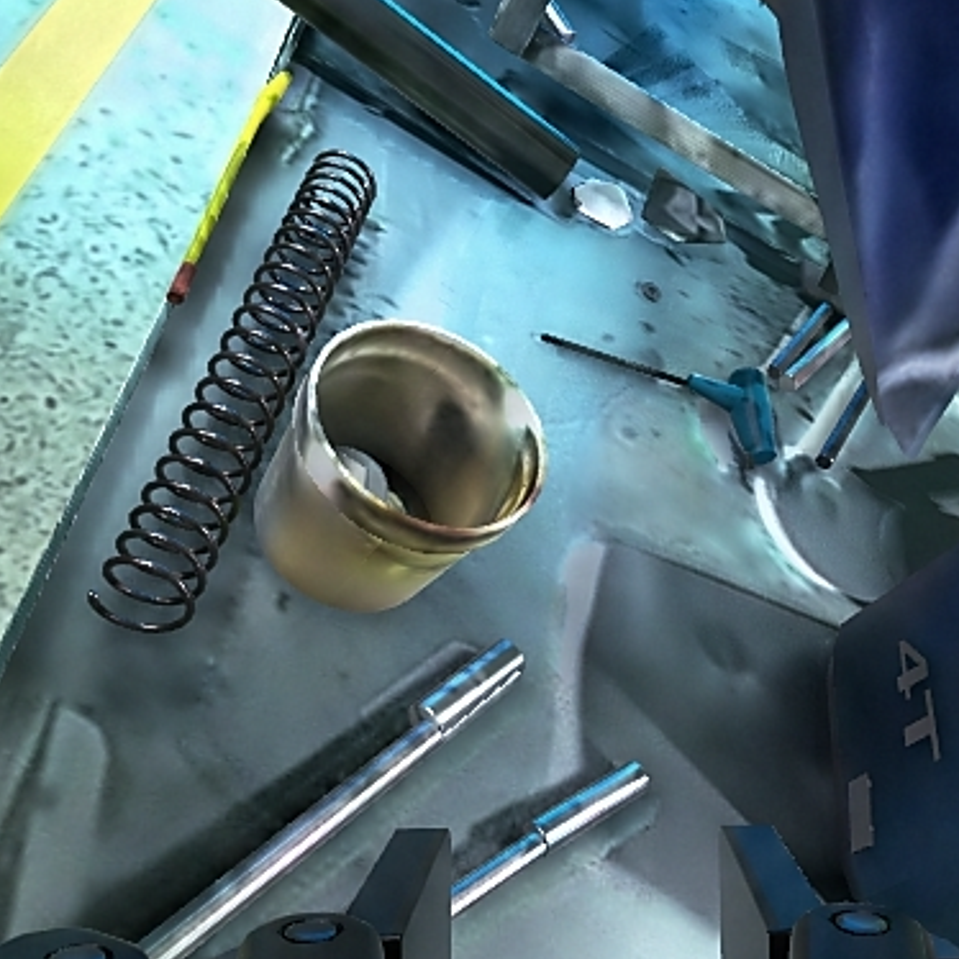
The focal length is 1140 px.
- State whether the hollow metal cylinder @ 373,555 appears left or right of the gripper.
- left
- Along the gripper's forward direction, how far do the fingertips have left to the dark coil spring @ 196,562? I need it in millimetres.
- 244 millimetres
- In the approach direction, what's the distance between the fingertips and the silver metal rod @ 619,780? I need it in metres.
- 0.31 metres
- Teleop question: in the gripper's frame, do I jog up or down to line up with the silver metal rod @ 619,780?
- down
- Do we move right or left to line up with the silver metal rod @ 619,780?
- right
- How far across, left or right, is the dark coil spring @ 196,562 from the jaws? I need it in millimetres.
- left by 133 millimetres
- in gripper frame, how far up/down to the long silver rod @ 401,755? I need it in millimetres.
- down by 40 millimetres
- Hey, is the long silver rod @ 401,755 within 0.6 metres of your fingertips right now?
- yes
